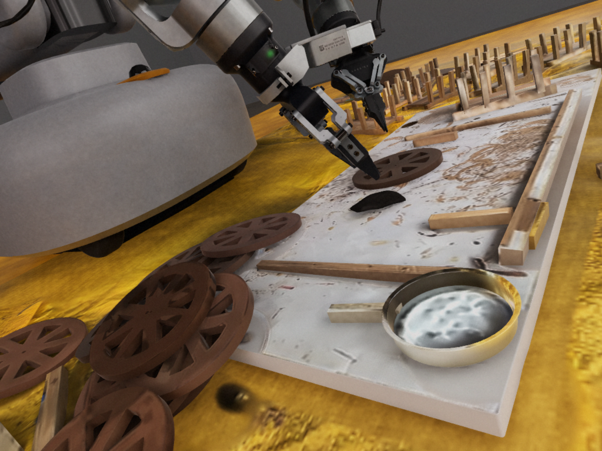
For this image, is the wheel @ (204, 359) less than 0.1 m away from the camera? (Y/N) N
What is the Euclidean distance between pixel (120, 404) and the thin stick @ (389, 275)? 0.221 m
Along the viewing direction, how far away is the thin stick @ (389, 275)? 0.329 m
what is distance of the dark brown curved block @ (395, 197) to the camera 0.479 m
